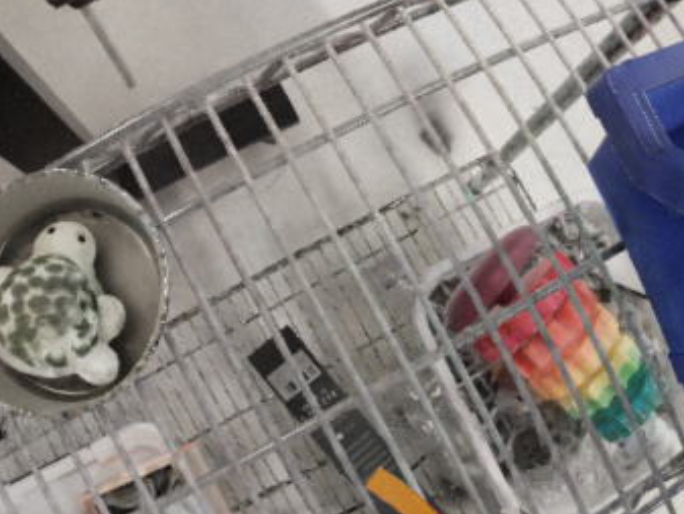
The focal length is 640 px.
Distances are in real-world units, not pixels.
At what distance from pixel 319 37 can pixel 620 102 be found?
0.14 metres

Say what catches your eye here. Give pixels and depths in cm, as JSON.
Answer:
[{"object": "turtle toy", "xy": [78, 319], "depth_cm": 21.5}]

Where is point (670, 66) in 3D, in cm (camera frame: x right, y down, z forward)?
(11.6, -7.0, 19.9)

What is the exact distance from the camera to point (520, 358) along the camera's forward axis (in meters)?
0.65

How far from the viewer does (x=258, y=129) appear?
930 millimetres

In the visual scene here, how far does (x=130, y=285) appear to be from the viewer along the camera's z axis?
0.25m

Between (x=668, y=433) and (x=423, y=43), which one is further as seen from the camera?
(x=668, y=433)

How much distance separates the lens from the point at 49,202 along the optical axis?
9.93 inches

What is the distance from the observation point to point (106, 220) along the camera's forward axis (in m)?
0.26

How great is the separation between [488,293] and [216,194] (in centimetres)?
40.7

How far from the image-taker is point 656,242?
232mm

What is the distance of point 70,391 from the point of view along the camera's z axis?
242 mm

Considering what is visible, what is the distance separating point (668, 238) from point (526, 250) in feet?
1.33

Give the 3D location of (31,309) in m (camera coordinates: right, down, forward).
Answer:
(-0.112, 0.017, 0.210)

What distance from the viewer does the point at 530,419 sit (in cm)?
71.9

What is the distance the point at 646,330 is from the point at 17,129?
755 mm
